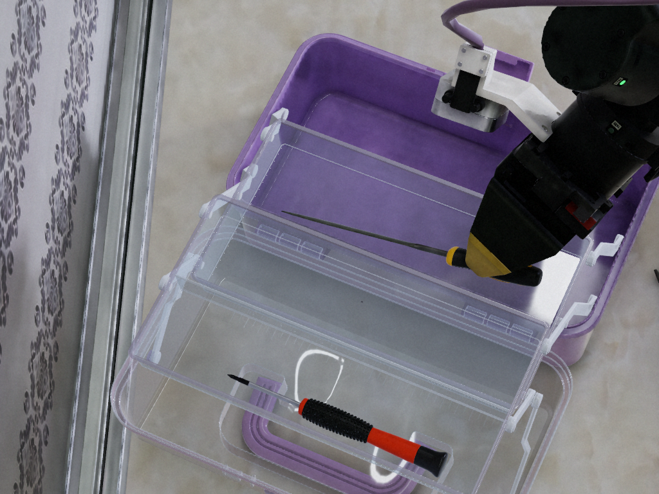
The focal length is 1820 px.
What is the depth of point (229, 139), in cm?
133.4
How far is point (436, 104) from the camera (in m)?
1.13
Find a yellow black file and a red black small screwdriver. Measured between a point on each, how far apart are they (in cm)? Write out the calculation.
Yellow black file: pixel (457, 259), depth ≈ 115.8 cm
Red black small screwdriver: pixel (334, 415), depth ≈ 109.6 cm
Gap across the image ≈ 12.3 cm
Depth gap = 115.8 - 109.6 = 6.2 cm
Total distance = √(gap across the image² + depth gap²) = √(12.3² + 6.2²) = 13.8 cm
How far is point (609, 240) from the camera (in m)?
1.28
